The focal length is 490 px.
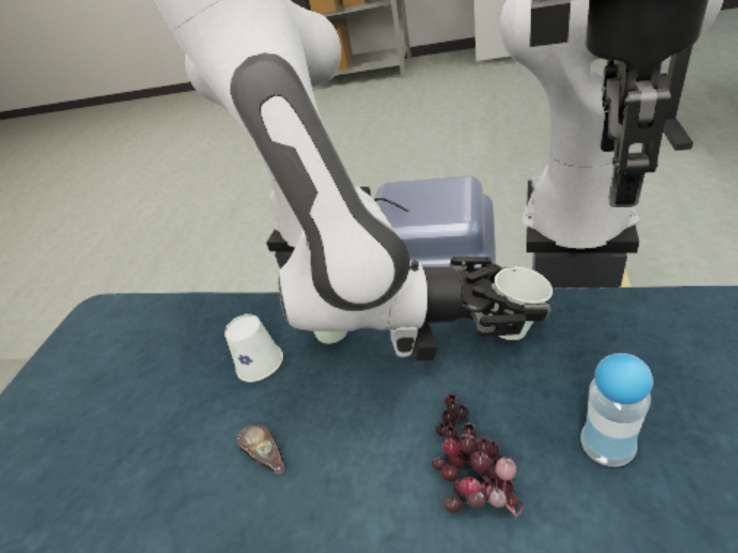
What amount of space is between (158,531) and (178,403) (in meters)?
0.19

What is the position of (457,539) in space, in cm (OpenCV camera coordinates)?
(9.4, 28.2, 51.6)

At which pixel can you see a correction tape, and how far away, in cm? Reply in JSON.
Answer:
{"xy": [254, 445], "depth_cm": 63.1}

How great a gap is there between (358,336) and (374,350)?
4.3cm

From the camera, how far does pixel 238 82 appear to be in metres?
0.41

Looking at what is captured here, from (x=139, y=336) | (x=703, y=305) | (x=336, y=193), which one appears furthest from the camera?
(x=139, y=336)

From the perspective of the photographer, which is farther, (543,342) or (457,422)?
(543,342)

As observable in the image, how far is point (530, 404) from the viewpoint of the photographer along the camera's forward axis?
2.045 ft

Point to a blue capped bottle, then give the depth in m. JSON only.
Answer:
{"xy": [604, 441], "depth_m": 0.523}

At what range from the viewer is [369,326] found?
1.996 ft

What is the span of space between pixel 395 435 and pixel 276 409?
0.592 ft

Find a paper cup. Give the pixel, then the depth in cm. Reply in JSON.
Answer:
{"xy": [517, 289], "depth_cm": 70.2}

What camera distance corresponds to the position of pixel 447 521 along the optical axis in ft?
1.74

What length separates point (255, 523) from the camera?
22.31 inches

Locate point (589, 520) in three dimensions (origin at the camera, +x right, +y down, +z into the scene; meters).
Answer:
(0.231, 0.256, 0.508)

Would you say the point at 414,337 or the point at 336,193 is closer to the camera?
the point at 336,193

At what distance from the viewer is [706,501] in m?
0.50

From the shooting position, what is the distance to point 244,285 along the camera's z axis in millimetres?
2182

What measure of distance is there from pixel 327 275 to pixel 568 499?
359 mm

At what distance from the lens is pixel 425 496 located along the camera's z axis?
1.825 ft
